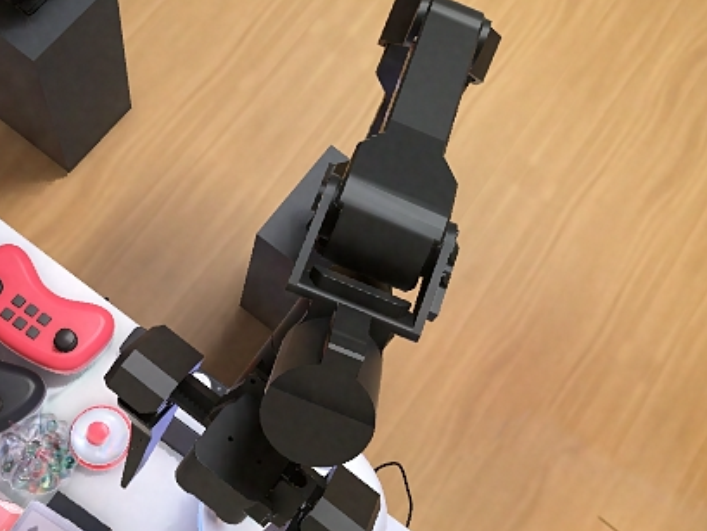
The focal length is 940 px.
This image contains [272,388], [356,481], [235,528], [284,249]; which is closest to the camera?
[272,388]

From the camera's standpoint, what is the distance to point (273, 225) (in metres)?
1.049

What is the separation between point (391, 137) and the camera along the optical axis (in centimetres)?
53.8

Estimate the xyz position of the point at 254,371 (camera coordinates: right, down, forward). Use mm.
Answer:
(-57, 61, 540)

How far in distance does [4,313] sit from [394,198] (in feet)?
1.884

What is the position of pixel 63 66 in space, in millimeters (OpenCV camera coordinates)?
(-351, -240, 1128)

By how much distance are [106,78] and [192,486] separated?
87.9 centimetres

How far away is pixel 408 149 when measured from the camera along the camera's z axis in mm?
535

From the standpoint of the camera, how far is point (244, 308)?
1368mm

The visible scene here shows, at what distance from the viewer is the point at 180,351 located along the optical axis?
589mm

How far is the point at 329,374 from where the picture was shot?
45.0 centimetres

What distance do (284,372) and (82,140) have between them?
3.233 feet

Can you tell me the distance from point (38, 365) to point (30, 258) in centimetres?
11.3

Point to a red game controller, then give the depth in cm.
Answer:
(42, 320), 93.8 cm

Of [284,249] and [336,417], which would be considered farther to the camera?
[284,249]

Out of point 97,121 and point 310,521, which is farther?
point 97,121

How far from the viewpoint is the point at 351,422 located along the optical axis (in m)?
0.457

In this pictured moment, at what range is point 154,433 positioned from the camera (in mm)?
585
